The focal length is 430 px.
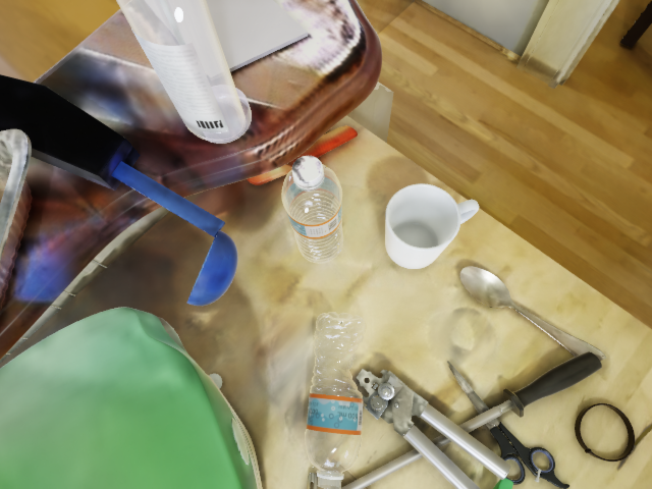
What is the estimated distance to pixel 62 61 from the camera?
521 mm

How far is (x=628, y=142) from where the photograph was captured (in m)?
1.623

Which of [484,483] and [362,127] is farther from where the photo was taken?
[362,127]

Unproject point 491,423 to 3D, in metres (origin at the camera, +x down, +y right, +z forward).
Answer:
(0.203, 0.187, 0.492)

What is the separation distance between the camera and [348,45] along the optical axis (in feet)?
1.648

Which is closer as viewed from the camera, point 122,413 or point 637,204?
point 122,413

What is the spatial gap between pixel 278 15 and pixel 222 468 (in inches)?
19.13

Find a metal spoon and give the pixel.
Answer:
(497, 294)

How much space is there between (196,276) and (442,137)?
1346 millimetres

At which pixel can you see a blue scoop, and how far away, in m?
(217,270), 0.390 m

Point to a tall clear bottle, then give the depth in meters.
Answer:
[183,30], 0.327 meters

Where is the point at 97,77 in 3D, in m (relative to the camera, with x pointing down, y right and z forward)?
(-0.201, -0.276, 0.507)

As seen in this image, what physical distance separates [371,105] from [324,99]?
1.748 ft

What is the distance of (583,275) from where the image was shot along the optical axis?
1.458 metres

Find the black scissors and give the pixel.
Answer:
(528, 459)

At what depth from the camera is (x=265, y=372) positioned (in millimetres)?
528

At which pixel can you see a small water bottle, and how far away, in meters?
[304,210], 0.417 meters

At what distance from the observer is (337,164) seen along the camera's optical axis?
24.62 inches

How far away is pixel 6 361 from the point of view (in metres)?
0.549

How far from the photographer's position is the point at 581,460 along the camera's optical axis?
0.478 metres

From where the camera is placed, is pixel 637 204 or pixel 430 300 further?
pixel 637 204

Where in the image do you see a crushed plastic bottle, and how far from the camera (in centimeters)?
[332, 354], 49.6 centimeters

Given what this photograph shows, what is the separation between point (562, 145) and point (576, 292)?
1307mm
